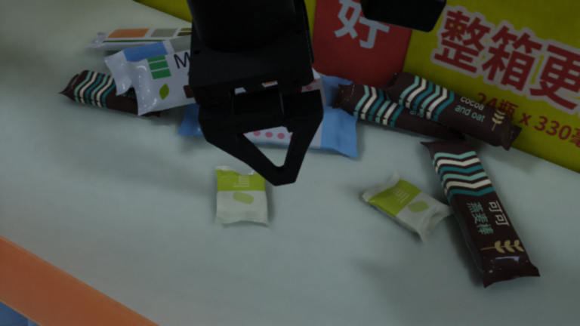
the little green white sweet at pixel column 242, row 187 depth ... 0.473 m
camera proximity the spot at column 531, row 112 vs the spot at column 294, row 167 ... the spot at column 294, row 167
distance camera to the dark brown candy bar at pixel column 489, row 227 ... 0.452 m
depth to the spot at column 255, row 195 ... 0.469 m
sensor-to-spot at column 302, row 60 distance ... 0.330 m
